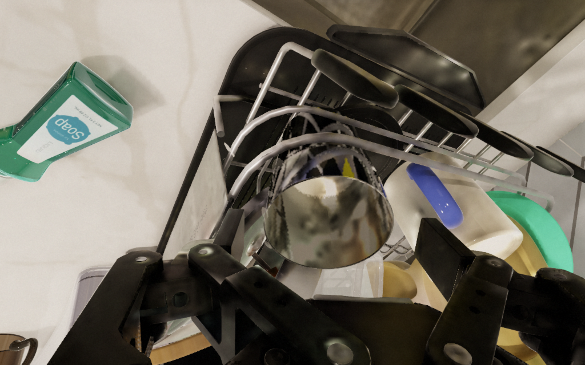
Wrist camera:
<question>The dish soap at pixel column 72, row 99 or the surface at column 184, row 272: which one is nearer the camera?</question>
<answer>The surface at column 184, row 272 is closer.</answer>
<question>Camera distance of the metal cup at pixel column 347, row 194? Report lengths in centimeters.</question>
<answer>Its depth is about 22.4 cm.</answer>
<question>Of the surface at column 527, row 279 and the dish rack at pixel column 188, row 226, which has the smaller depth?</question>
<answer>The surface at column 527, row 279 is nearer the lens.</answer>
